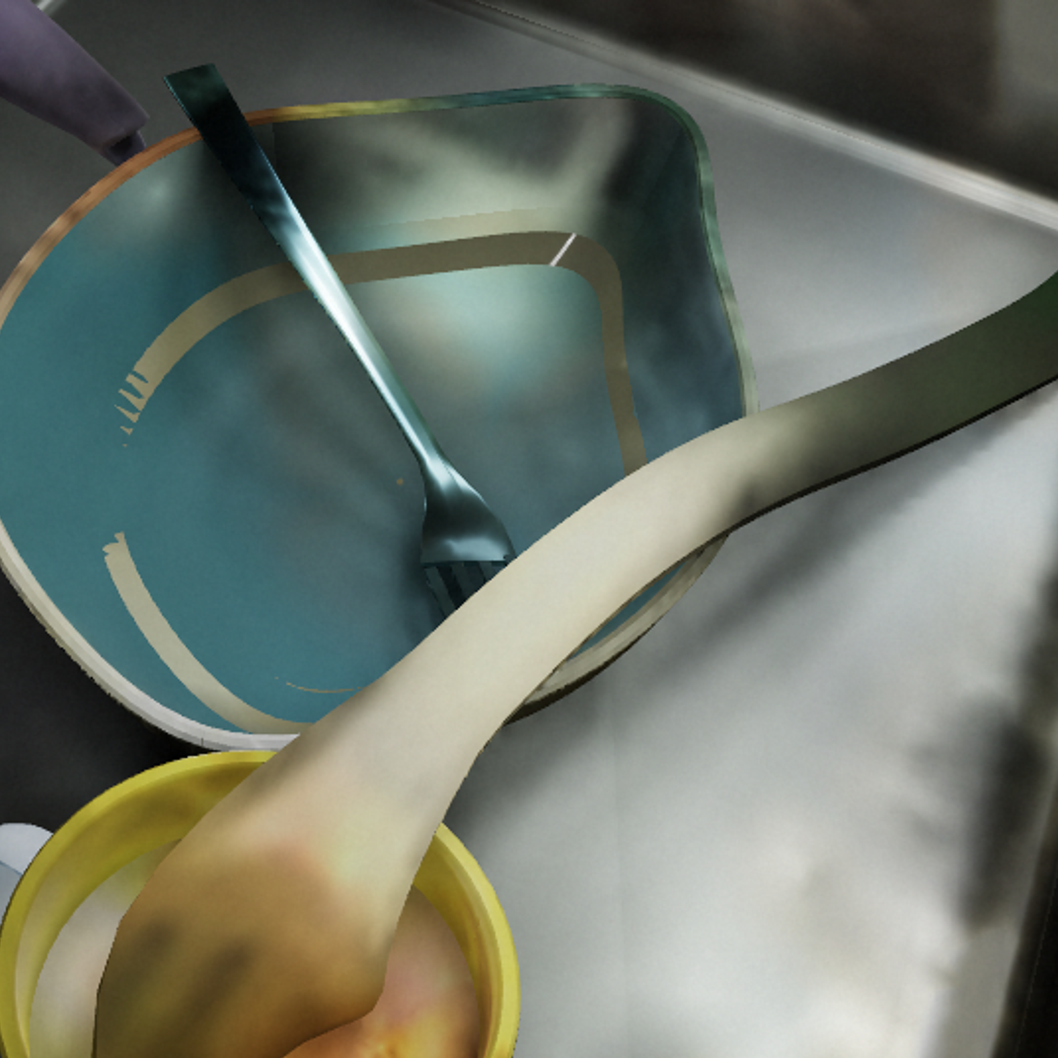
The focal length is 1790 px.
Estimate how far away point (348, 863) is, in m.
0.312
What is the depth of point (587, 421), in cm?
48.1
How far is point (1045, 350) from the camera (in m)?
0.520
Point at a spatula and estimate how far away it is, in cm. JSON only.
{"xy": [334, 885], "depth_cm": 31.0}
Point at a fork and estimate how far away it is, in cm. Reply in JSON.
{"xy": [462, 541], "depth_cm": 43.9}
